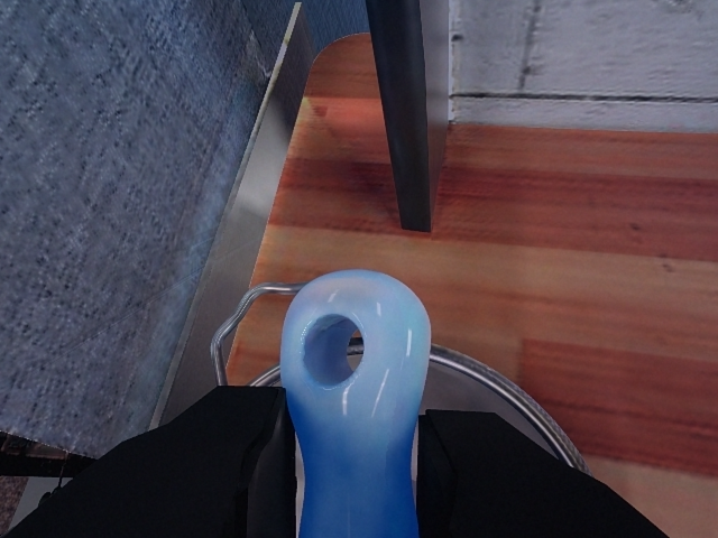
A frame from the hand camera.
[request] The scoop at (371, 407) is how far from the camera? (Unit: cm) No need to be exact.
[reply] 6 cm
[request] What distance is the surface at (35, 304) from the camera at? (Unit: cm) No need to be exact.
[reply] 13 cm
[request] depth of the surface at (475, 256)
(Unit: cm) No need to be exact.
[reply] 15 cm
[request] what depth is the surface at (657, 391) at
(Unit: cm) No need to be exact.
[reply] 13 cm
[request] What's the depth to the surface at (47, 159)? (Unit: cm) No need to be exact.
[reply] 13 cm
